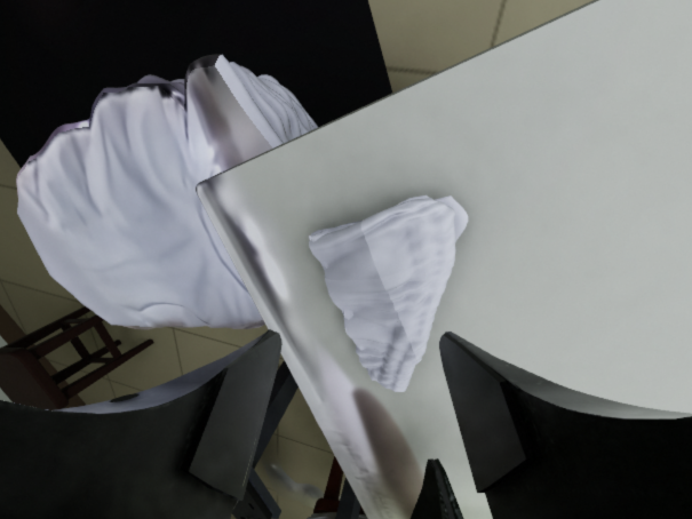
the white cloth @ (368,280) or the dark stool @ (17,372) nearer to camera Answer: It's the white cloth.
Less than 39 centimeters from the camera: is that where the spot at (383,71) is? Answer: No
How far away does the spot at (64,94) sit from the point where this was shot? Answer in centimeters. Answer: Looks like 112.7 centimeters.
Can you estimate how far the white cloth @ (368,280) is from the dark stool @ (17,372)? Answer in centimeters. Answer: Just about 165.5 centimeters.
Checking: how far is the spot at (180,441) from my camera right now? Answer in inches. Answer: 2.8 inches, roughly.
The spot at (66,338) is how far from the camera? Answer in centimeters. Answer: That's 121.9 centimeters.
